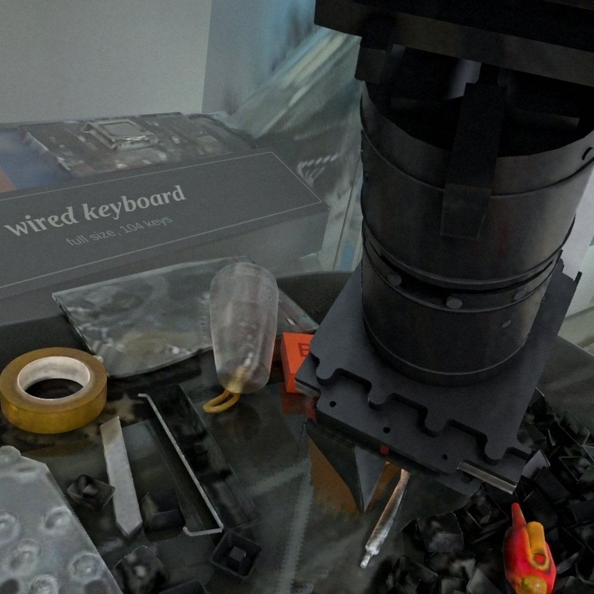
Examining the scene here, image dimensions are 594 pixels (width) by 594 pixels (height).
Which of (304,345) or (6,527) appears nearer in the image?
(6,527)

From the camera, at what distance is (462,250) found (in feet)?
0.527

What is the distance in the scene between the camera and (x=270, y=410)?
0.365 metres

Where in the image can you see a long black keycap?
[188, 434]

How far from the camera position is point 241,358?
350 millimetres

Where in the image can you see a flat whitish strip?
[123, 494]

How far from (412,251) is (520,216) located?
0.096 ft

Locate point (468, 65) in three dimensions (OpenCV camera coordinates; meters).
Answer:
(0.036, -0.049, 0.142)

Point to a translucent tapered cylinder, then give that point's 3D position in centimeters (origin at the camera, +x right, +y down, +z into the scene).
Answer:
(246,303), at (-2.8, 0.4, 37.7)

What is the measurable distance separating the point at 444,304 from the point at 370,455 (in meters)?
0.103

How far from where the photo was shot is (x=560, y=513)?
12.19 inches

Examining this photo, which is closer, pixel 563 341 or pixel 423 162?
pixel 423 162

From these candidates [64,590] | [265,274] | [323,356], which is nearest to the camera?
[323,356]

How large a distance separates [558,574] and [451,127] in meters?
0.242

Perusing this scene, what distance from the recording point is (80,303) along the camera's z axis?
413 millimetres

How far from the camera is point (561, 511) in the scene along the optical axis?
30.8cm

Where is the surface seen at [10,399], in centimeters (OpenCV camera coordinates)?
(-13.7, 4.9, 31.9)

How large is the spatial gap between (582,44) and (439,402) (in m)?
0.124

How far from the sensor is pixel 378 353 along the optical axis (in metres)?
0.227

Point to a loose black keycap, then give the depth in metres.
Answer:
[135, 567], 0.262 metres

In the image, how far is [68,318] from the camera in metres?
0.401
